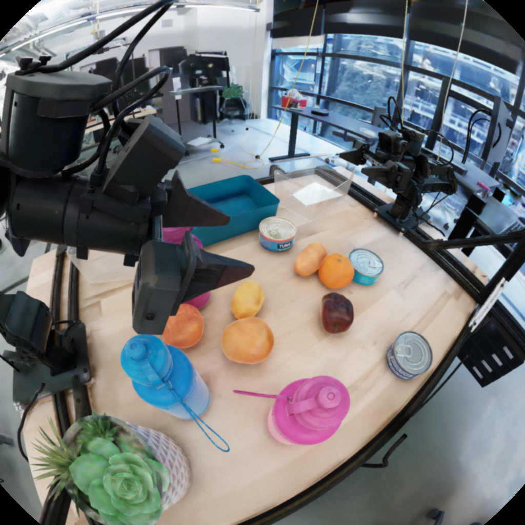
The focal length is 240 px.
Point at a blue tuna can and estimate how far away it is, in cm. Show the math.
Pixel: (276, 236)
Edges: (259, 234), (295, 234)
Apparent size = 295 − 259 = 36 px
Real size ≈ 8.3 cm
Depth = focal length × real size ÷ apparent size = 240 × 8.3 ÷ 36 = 55.3 cm
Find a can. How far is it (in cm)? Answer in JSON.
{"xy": [405, 361], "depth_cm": 32.4}
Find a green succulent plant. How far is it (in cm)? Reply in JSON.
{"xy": [113, 477], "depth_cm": 11.2}
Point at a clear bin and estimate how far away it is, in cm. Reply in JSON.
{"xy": [316, 193], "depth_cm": 55.1}
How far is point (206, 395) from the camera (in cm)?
28.2
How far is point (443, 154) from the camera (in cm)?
94.5
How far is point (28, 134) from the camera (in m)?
0.070
